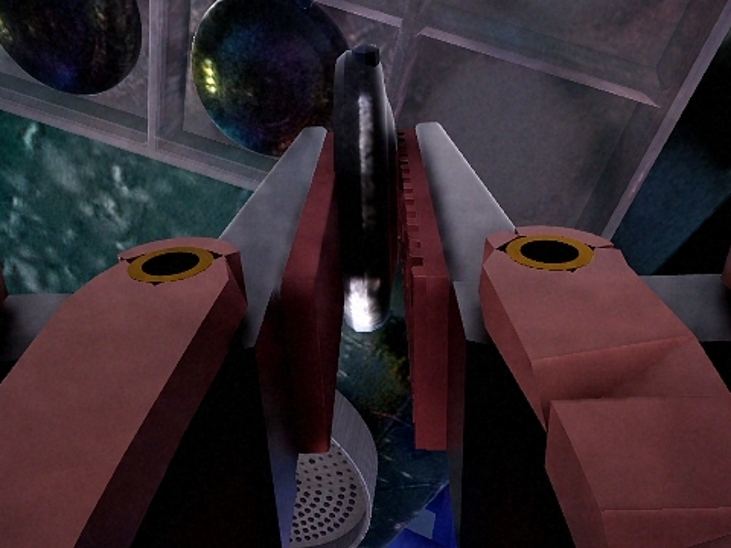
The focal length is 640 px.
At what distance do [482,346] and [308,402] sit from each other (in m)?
0.023

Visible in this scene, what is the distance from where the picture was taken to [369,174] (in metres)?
0.084

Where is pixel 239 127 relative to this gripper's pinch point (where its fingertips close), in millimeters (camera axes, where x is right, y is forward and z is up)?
(-36, 69, 26)

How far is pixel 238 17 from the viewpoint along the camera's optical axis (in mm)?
161

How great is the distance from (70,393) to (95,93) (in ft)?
0.573

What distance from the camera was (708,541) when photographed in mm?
23

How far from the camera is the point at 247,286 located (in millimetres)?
53

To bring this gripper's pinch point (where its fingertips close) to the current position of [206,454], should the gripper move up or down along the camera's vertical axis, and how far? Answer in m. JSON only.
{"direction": "down", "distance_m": 0.028}

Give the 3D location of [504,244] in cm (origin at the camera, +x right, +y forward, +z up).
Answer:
(1.0, 4.7, 0.2)

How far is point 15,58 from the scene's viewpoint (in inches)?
7.17

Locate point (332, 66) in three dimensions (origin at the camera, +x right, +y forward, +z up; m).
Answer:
(-0.008, 0.163, 0.053)

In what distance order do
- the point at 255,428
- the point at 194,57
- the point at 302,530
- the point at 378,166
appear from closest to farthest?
the point at 255,428, the point at 378,166, the point at 194,57, the point at 302,530

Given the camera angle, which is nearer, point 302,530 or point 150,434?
point 150,434

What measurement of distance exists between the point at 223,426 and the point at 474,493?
2.0 cm

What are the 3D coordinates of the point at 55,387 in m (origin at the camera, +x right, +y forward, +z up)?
(-0.016, 0.033, -0.006)

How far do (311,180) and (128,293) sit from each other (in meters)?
0.044

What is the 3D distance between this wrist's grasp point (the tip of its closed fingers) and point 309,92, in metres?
0.069

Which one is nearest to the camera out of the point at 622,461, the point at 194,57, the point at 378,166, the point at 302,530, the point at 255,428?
the point at 622,461

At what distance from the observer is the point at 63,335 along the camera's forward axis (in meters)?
0.037

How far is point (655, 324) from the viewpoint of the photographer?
35 millimetres

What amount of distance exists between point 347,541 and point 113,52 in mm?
200

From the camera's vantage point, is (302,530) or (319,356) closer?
(319,356)

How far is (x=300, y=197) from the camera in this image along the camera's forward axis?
7.5cm

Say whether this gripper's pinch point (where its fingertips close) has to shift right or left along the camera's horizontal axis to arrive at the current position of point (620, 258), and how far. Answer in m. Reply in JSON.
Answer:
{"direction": "right", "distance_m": 0.016}

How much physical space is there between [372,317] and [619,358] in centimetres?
6.3

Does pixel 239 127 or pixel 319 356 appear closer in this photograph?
pixel 319 356

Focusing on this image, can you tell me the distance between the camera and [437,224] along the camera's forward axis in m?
0.067
